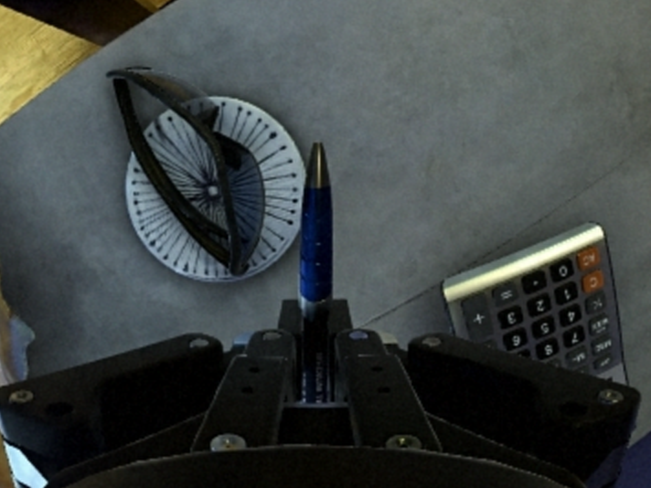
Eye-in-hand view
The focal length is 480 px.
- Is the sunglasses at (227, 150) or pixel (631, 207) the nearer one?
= sunglasses at (227, 150)
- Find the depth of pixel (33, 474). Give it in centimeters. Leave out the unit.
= 7.0
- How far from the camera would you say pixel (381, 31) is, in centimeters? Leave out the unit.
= 24.9
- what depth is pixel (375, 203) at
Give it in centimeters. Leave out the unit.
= 26.9
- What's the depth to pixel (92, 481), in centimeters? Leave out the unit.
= 3.3
